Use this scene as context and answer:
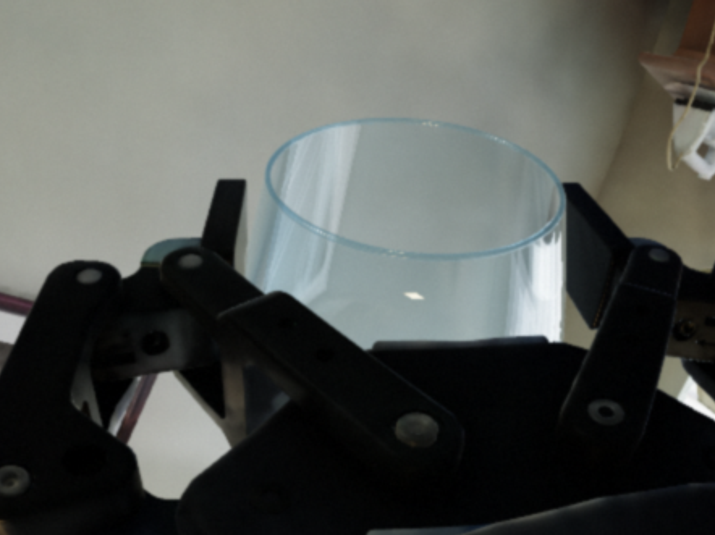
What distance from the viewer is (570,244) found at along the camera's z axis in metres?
0.15

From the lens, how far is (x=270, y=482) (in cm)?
7.6

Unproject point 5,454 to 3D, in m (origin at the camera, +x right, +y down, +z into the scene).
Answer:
(-0.043, 0.025, 0.071)

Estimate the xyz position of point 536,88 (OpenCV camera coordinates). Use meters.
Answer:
(0.385, -0.370, 1.296)

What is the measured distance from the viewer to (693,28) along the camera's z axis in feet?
3.56

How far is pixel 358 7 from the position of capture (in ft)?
3.10

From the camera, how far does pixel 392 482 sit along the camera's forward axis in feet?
0.25

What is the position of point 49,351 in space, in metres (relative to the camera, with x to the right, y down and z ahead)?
(-0.046, 0.014, 0.089)

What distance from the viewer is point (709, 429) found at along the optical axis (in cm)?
8.5

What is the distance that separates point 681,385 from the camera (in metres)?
1.38

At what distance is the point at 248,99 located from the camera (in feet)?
2.95

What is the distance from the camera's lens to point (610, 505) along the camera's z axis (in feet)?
0.14
